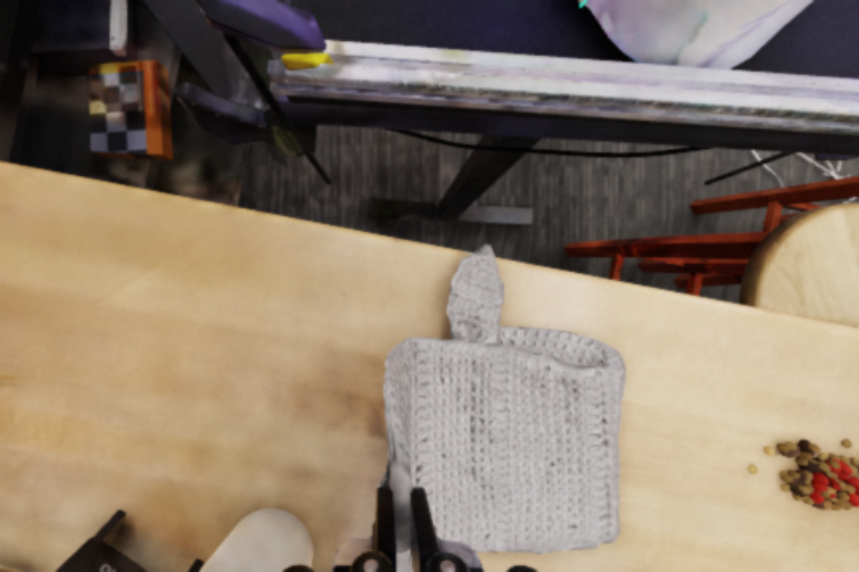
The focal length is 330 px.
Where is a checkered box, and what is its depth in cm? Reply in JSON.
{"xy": [140, 116], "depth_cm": 70.3}
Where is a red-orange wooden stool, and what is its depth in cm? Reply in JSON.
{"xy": [765, 197], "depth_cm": 95.3}
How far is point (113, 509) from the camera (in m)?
0.22
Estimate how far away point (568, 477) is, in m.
0.21
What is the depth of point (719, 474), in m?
0.22
